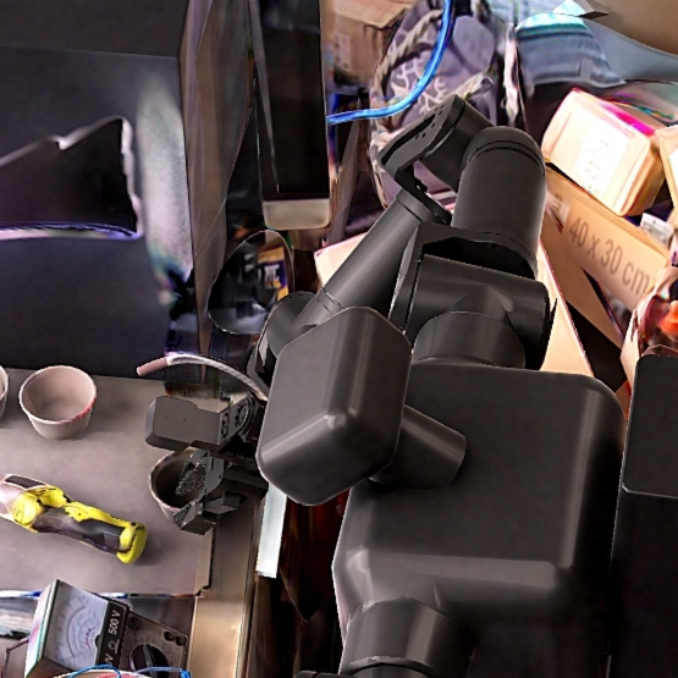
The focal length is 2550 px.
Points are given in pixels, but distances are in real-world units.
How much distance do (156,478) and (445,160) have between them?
59.0cm

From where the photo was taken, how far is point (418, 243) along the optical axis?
2.288 m

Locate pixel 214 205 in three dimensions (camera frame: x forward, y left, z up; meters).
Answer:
(3.032, 0.148, 0.158)

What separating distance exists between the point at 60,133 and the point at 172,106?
13.6 cm

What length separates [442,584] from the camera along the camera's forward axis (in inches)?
79.56

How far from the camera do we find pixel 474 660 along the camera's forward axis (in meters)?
2.061

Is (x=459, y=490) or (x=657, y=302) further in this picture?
(x=657, y=302)

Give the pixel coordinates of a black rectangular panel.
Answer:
(296, 42)

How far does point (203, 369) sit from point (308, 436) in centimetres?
102.1

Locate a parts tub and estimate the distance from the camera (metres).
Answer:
(60, 391), 3.004 metres

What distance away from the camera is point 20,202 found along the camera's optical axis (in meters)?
2.832

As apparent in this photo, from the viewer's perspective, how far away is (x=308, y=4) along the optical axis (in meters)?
2.861

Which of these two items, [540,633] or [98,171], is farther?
[98,171]

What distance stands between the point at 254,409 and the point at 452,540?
600mm

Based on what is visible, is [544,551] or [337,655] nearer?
[544,551]

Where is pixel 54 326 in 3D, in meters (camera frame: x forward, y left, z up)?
(2.979, 0.332, 0.014)

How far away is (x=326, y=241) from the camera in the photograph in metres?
3.160

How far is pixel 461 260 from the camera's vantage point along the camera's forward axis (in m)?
2.322

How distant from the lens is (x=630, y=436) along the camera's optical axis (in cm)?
200.3
